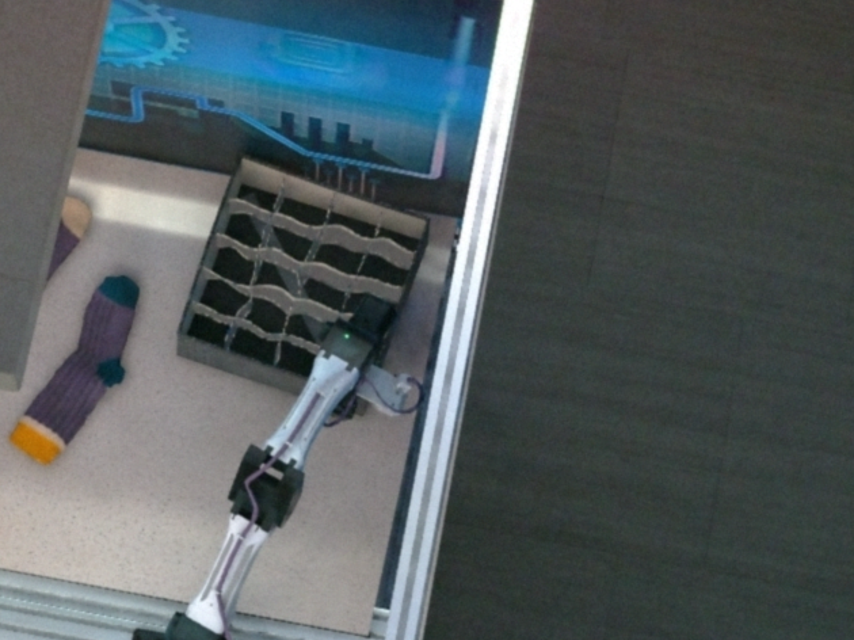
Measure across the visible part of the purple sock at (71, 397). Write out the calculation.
Real size ≈ 32.1 cm
Edge pixels: (36, 459), (137, 286)
Size in pixels = sqrt((137 - 36)^2 + (459 - 286)^2) = 200 px
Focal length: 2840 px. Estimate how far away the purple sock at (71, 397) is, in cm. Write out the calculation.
Distance = focal length * real size / size in pixels = 2840 * 32.1 / 200 = 455.8 cm
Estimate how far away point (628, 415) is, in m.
5.340
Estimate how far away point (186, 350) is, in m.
4.448
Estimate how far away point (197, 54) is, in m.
4.161
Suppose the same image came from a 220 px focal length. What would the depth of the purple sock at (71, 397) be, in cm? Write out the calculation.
Distance = focal length * real size / size in pixels = 220 * 32.1 / 200 = 35.3 cm
